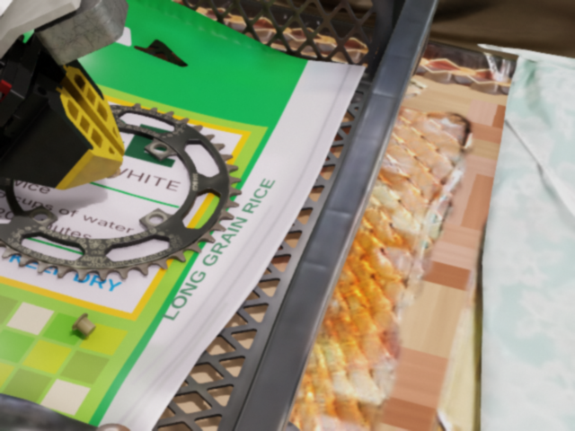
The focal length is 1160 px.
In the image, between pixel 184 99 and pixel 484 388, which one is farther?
pixel 184 99

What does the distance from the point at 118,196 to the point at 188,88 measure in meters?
0.120

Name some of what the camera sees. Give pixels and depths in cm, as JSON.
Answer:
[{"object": "grey chainring", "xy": [176, 227], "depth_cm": 70.1}, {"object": "chainring bolt", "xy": [80, 325], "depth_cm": 63.0}, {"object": "black plastic crate", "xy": [332, 240], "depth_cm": 56.5}]

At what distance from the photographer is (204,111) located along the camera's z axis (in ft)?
2.610

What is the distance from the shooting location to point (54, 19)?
1.968 ft

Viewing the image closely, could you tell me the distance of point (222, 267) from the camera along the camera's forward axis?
0.681 meters

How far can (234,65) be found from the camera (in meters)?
0.832

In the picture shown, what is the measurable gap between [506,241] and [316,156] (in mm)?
134

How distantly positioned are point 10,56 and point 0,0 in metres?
0.239

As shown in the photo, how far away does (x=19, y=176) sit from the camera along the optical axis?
663mm

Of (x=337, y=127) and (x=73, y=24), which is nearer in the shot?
(x=73, y=24)

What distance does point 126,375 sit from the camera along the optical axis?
0.616 m

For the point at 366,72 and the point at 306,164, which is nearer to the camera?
the point at 306,164

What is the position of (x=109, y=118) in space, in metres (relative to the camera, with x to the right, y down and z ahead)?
(-0.107, -0.058, 0.692)

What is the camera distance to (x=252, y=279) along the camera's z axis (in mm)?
671

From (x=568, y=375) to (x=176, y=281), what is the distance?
8.98 inches

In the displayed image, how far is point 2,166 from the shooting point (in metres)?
0.659

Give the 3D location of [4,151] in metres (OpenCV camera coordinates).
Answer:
(-0.161, -0.037, 0.660)
